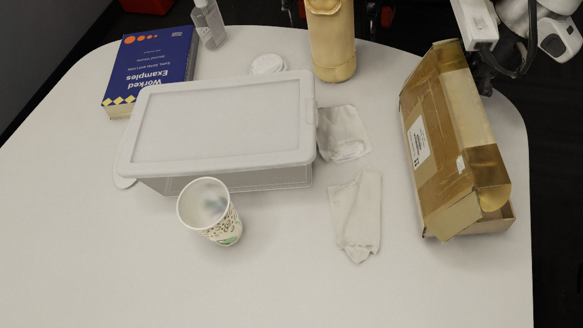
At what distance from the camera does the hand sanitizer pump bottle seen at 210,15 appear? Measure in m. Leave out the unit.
0.877

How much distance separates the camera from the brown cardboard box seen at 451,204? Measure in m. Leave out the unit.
0.498

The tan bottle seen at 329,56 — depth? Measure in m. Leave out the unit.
0.756

